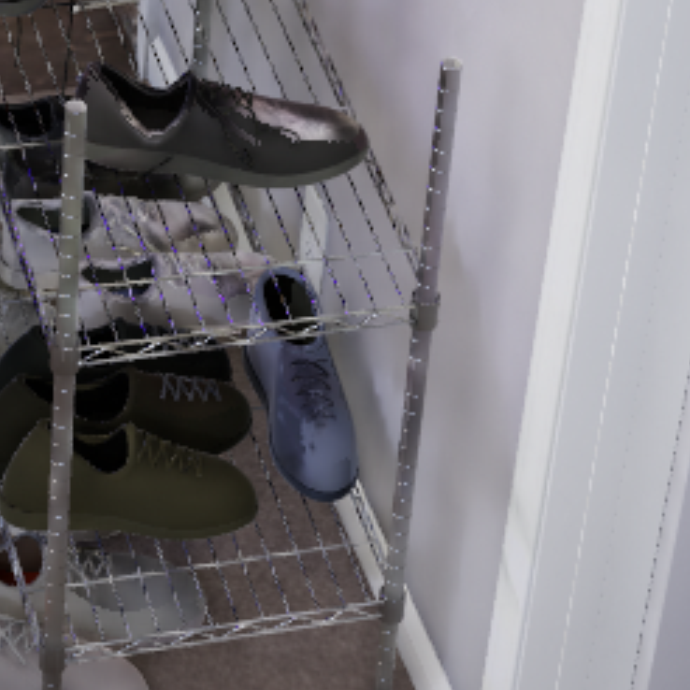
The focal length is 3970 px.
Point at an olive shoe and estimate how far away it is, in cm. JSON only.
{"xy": [211, 497], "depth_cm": 439.0}
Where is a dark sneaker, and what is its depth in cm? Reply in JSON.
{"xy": [239, 152], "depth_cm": 418.4}
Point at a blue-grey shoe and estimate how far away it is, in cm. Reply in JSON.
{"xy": [323, 430], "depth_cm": 446.5}
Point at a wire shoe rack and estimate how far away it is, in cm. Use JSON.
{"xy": [394, 573], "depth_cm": 434.2}
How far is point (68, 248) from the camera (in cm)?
390.7
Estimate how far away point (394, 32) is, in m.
4.281
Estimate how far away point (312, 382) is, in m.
4.490
